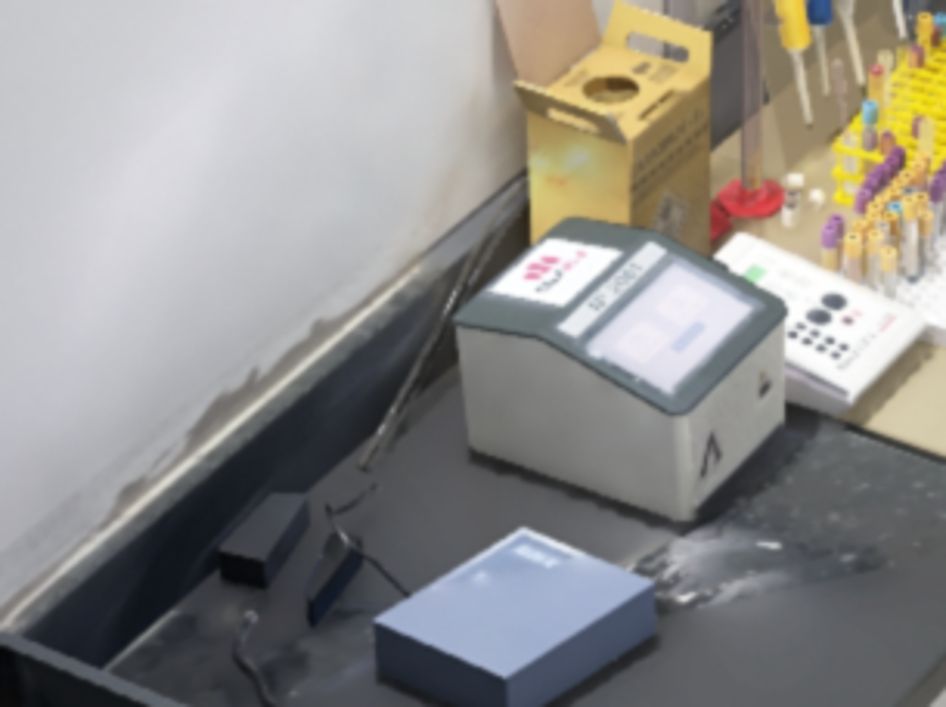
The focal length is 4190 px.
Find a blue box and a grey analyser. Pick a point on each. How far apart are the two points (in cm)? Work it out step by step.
Blue box: pixel (497, 612), depth ~ 353.3 cm
Grey analyser: pixel (665, 379), depth ~ 366.5 cm
Difference in the image plane ~ 24.6 cm
Depth difference = 366.5 - 353.3 = 13.2 cm
Total distance = sqrt(difference in the image plane**2 + depth difference**2) = sqrt(24.6**2 + 13.2**2) = 27.9 cm
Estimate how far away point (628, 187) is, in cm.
384.2
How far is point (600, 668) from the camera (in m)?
3.560
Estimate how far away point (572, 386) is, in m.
3.683
